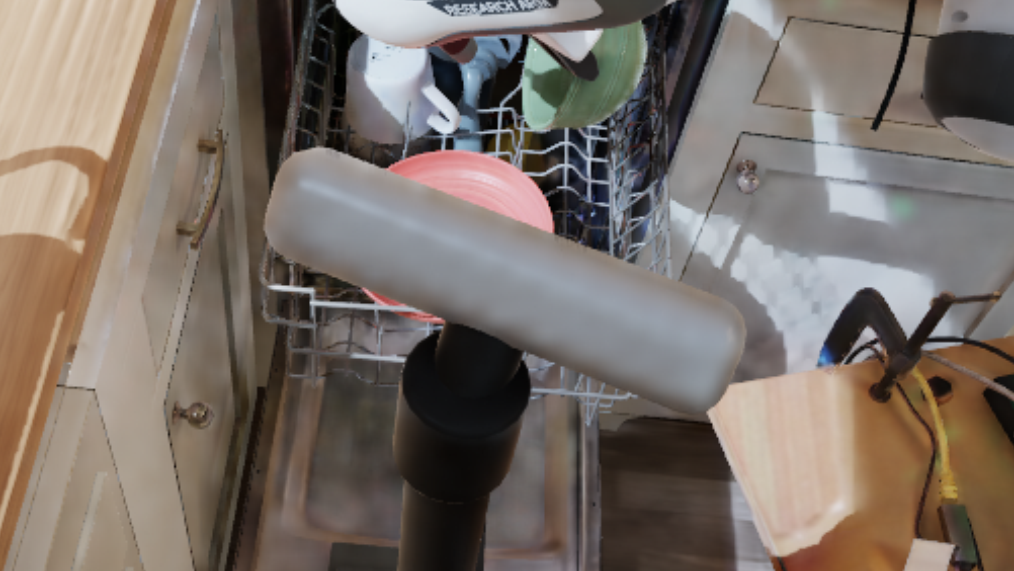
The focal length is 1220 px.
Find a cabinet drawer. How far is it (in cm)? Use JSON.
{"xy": [169, 280], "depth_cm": 104.4}
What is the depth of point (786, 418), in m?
1.028
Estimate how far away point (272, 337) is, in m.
1.748
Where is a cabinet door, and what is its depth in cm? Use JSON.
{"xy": [193, 408], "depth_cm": 112.6}
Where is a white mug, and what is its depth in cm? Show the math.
Location: (381, 100)
Opposite edges: (346, 87), (441, 92)
Span in pixels = sqrt((441 - 346)^2 + (92 - 87)^2) = 95 px
Real span: about 9.9 cm
Depth = focal length * real span / span in pixels = 1220 * 9.9 / 95 = 127.1 cm
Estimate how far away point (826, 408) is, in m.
1.039
